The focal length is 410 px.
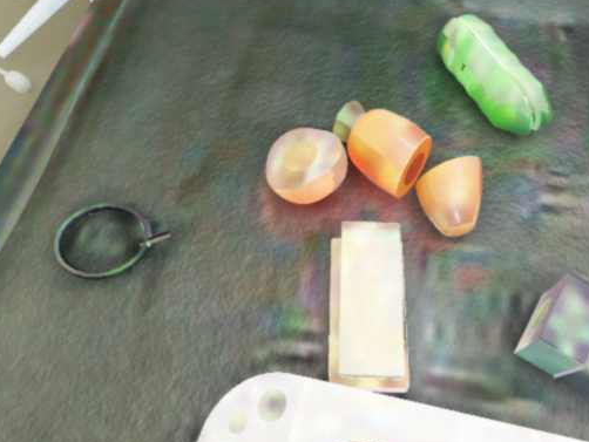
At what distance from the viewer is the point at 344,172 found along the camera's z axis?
8.90 inches

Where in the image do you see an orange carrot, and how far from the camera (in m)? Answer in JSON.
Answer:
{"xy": [394, 168], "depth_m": 0.209}

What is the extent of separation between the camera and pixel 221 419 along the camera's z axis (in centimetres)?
17.6

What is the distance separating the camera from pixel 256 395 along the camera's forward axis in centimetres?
17.4

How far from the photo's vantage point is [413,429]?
14.7 centimetres

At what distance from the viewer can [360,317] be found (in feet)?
0.575

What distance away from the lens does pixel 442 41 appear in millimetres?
258

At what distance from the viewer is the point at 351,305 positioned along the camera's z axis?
0.586ft
